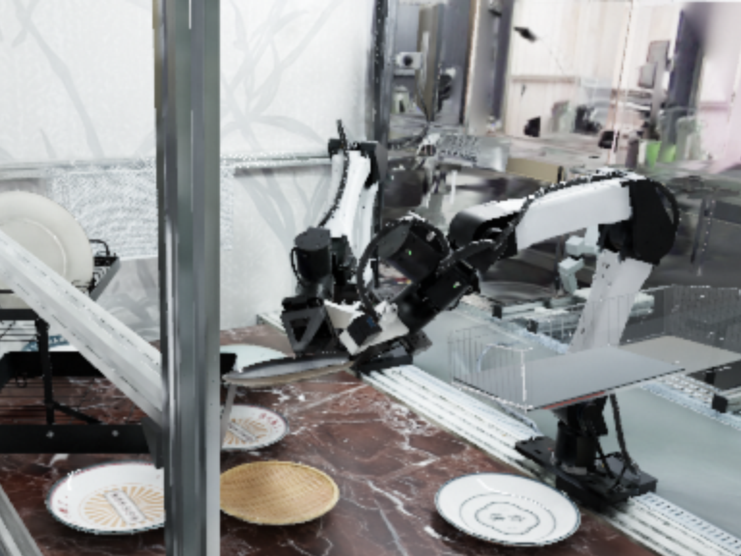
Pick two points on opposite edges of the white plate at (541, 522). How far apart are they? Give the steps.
Real size ≈ 19.9 cm
Edge pixels: (438, 509), (578, 509)
Size in the image = 578 - 438 = 140 px
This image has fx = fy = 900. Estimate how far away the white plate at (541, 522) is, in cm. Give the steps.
Distance = focal length · real size / size in the image = 900 · 19.9 / 140 = 127.9 cm
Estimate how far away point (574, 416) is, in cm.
131.5
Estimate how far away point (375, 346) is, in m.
1.224
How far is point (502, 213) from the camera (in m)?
1.167
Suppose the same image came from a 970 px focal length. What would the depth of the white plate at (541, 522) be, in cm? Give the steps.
Distance = focal length · real size / size in the image = 970 · 19.9 / 140 = 137.9 cm
